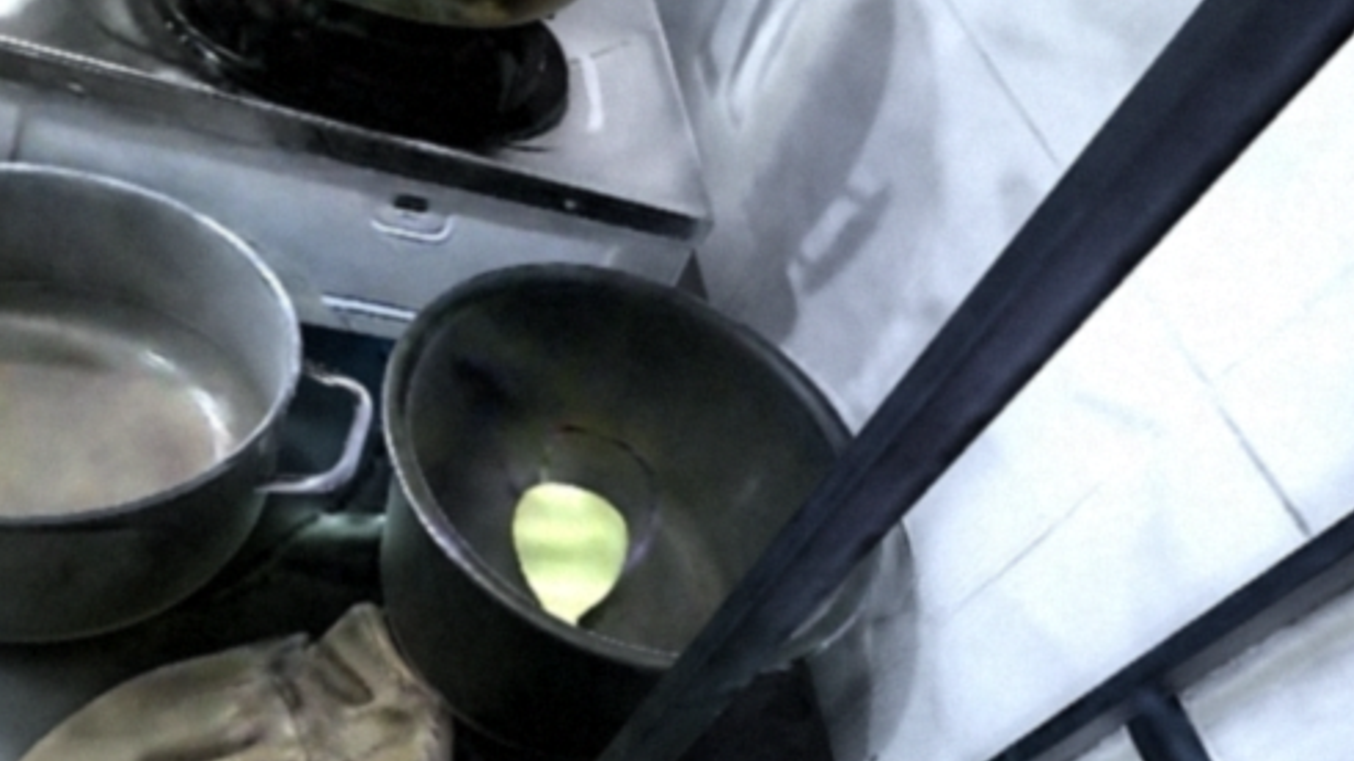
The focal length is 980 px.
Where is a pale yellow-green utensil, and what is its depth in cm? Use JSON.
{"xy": [577, 572], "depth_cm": 56.8}
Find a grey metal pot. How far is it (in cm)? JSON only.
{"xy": [119, 332], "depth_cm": 51.5}
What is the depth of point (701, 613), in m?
0.585
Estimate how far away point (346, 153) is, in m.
0.493
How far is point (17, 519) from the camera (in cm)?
35.9
